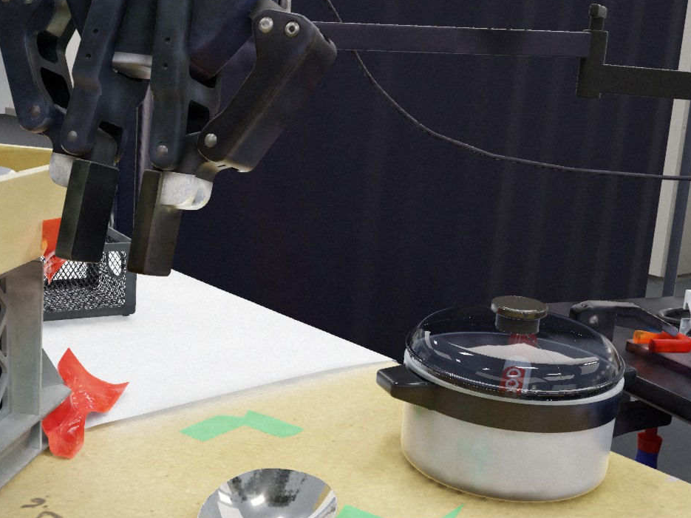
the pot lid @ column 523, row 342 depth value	517 mm
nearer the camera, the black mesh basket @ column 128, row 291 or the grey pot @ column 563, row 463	the grey pot
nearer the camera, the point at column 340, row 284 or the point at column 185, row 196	the point at column 185, row 196
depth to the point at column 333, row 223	1895 mm
